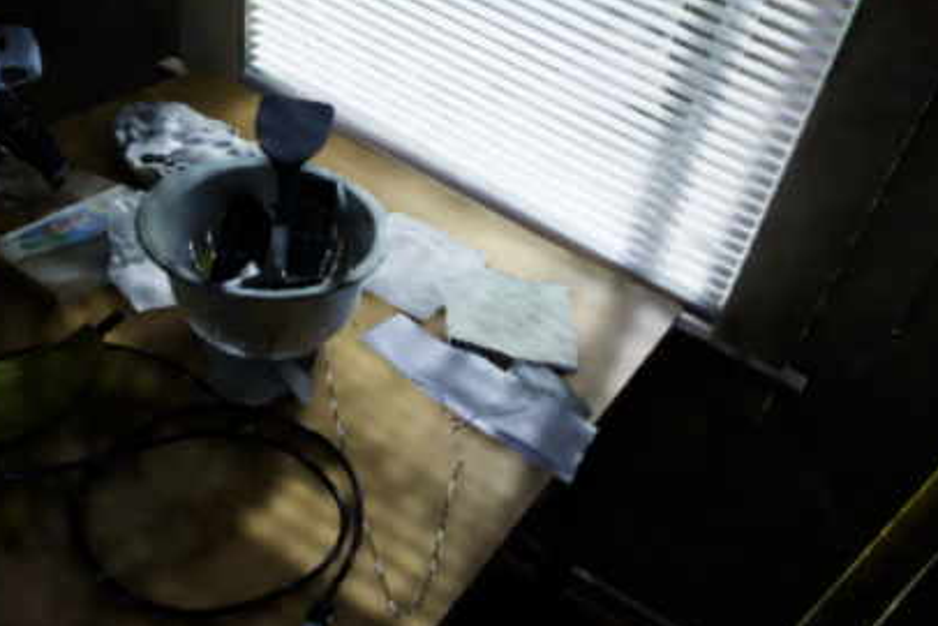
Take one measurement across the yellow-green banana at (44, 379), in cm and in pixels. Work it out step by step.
Real size ≈ 6.5 cm
Edge pixels: (33, 351), (58, 410)
Size in pixels = sqrt((58 - 33)^2 + (410 - 351)^2) = 64 px
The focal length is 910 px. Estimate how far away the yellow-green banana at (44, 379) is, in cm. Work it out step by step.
Distance from the camera = focal length * real size / size in pixels = 910 * 6.5 / 64 = 92.4 cm
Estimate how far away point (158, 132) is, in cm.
128.1
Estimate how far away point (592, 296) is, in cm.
129.1
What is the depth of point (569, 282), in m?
1.30
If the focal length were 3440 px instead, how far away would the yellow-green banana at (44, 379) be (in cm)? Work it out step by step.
Distance from the camera = focal length * real size / size in pixels = 3440 * 6.5 / 64 = 349.4 cm
